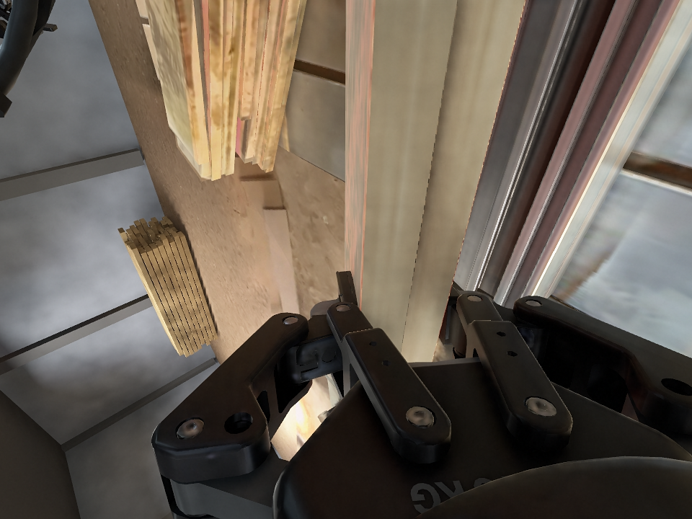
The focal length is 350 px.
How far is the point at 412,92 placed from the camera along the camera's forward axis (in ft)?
0.261

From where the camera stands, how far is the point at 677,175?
26.1cm

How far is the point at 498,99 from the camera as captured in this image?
0.290 ft

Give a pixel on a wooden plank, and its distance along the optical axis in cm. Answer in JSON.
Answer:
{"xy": [388, 111], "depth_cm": 8.2}

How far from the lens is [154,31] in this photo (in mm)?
426

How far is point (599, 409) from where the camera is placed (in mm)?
80

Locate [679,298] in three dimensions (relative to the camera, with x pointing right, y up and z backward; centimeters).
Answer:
(25.6, -3.0, -27.5)

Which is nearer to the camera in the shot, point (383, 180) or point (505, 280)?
point (383, 180)

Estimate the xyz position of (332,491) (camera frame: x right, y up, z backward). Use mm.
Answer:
(-2, -42, -63)

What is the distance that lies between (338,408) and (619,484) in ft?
0.188

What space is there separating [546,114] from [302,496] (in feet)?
0.896

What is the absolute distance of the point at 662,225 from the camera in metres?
0.265

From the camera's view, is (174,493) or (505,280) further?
(505,280)

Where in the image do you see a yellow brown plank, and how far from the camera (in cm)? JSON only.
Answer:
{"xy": [174, 47], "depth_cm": 40.2}

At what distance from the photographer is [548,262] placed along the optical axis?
10.44 inches

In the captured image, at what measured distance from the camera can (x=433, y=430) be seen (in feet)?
0.221

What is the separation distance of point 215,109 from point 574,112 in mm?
431

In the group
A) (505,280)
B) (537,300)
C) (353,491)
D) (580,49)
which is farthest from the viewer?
(505,280)

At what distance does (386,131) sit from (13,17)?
0.343 ft
